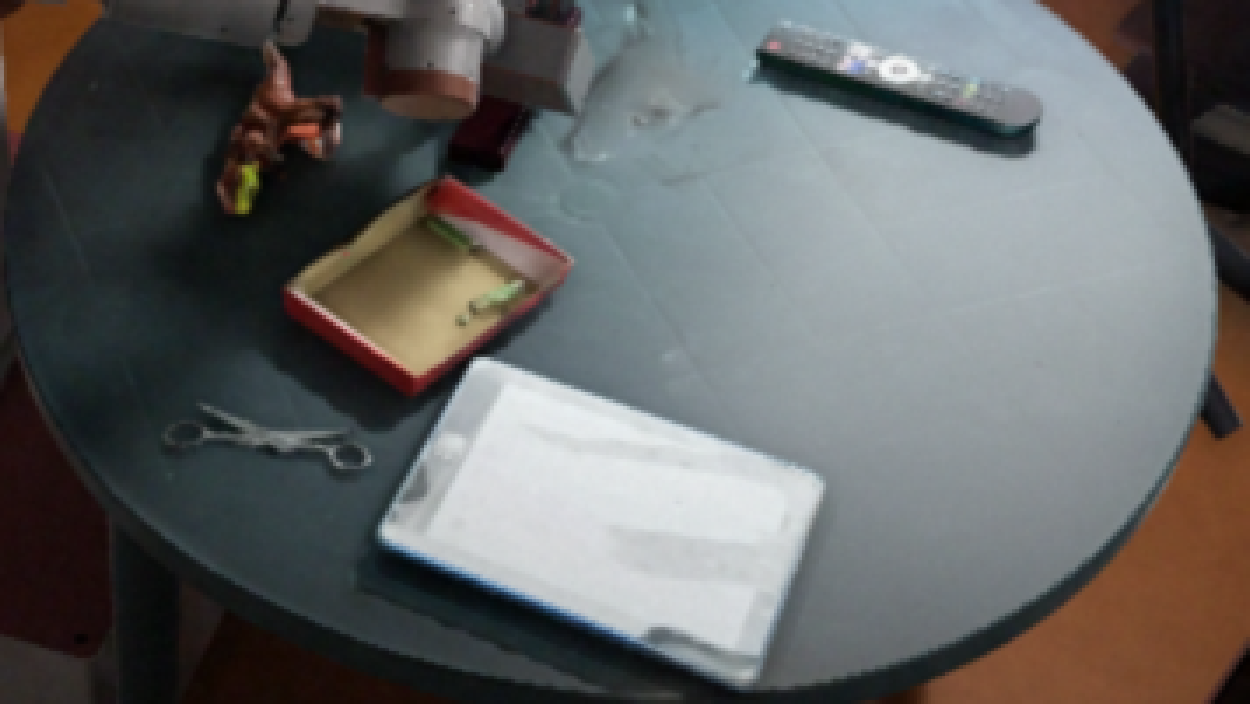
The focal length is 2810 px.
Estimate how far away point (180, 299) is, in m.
2.026
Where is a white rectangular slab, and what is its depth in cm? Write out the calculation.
Pixel: (635, 492)
Edges: (427, 443), (791, 587)
Span in the image = √((791 − 427)² + (587 − 443)²) = 391 px
Real span ≈ 26.3 cm
Depth = focal length × real span ÷ span in the image = 2810 × 26.3 ÷ 391 = 189.0 cm
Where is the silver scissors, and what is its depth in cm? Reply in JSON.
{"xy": [250, 439], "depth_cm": 192.6}
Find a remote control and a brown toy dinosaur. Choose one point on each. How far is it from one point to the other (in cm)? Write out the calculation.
Remote control: pixel (989, 117), depth ≈ 214.7 cm
Brown toy dinosaur: pixel (257, 124), depth ≈ 212.8 cm
Offset in the image plane ≈ 55.8 cm
Depth offset = 214.7 − 212.8 = 1.9 cm
Total distance = √(offset in the image plane² + depth offset²) = √(55.8² + 1.9²) = 55.8 cm
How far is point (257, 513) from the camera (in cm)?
188.2
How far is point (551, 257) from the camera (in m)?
2.030
